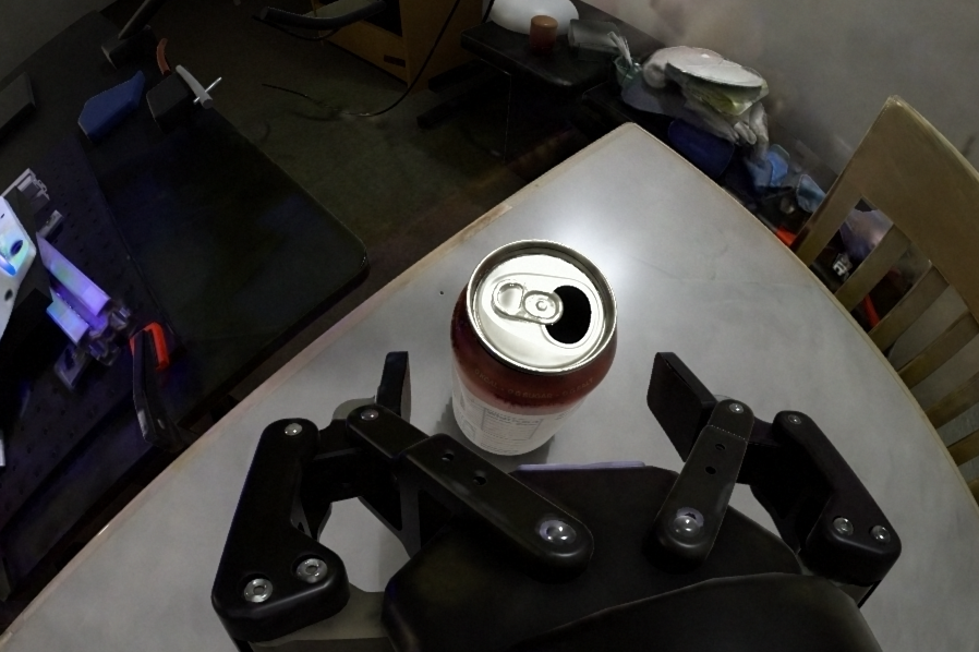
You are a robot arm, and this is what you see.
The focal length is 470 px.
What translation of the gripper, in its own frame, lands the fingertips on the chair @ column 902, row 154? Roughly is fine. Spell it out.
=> thirty-seven centimetres to the right, fourteen centimetres up, fifteen centimetres forward
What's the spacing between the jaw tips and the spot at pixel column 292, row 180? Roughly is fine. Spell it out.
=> thirty-one centimetres
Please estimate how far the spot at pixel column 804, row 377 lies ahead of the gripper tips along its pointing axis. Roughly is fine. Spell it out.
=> nine centimetres
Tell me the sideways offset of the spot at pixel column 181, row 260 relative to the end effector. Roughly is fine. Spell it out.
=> twenty-five centimetres to the left
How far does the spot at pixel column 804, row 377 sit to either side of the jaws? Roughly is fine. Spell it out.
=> twenty-three centimetres to the right
